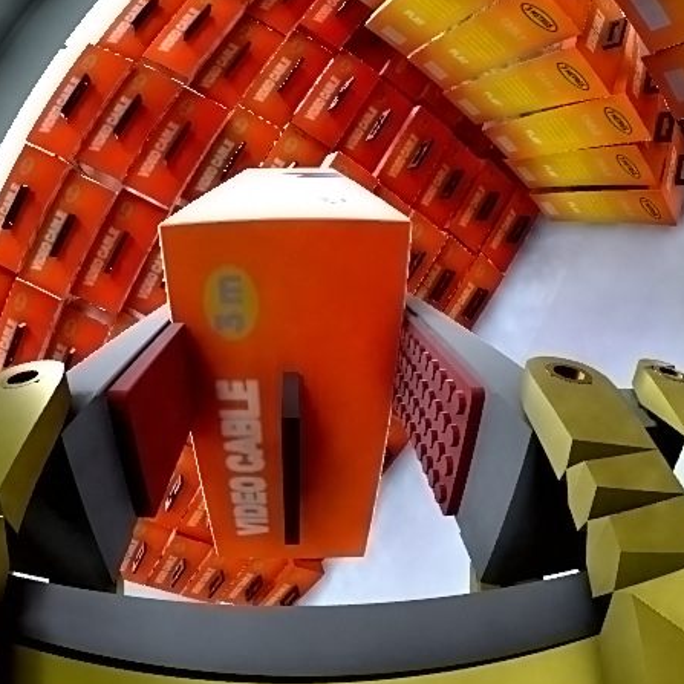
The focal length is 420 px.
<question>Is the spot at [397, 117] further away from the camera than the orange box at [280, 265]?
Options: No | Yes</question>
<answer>Yes</answer>
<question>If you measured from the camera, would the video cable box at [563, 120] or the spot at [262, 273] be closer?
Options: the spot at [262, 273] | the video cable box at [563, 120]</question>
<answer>the spot at [262, 273]</answer>
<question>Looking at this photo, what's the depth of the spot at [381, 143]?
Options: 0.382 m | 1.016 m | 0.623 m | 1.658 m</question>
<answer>0.382 m</answer>
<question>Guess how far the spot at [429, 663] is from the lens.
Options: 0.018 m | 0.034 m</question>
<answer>0.018 m</answer>
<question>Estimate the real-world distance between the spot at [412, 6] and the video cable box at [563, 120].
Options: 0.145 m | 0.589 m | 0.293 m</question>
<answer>0.145 m</answer>
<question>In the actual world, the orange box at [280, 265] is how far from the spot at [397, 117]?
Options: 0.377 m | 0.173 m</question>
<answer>0.377 m</answer>
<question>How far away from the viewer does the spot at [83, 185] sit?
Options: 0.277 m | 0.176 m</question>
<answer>0.277 m</answer>
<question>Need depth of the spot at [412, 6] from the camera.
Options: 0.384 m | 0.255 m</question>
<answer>0.255 m</answer>
